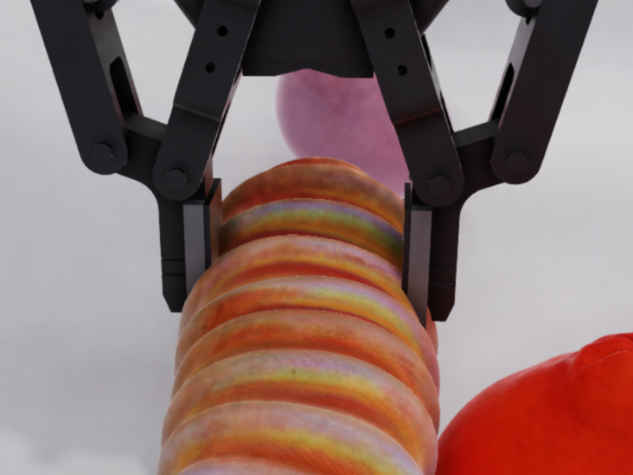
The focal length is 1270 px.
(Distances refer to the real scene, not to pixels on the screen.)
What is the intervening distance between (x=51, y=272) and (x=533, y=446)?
20.9 cm

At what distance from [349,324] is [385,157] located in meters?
0.14

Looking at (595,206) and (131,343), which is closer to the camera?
(131,343)

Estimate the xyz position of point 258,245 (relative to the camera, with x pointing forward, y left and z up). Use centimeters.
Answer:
(31.3, 1.4, -0.2)

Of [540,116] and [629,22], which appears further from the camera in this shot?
[629,22]

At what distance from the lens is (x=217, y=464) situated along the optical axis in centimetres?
25.3

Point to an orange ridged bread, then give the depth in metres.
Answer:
(276, 383), 0.271 metres

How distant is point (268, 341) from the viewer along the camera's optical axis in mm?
283

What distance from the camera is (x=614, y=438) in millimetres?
260

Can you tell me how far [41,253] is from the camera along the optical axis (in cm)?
43.3

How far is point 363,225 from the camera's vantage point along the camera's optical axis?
329 mm

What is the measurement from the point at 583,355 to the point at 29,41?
14.21 inches

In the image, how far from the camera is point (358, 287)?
300 millimetres

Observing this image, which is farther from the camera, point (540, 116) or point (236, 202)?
point (236, 202)

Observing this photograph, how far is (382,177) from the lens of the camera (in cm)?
42.8

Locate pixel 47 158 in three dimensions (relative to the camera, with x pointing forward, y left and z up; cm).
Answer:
(48.3, 10.3, 3.0)

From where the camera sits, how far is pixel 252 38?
29.7 centimetres

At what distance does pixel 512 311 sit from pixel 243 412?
0.550ft
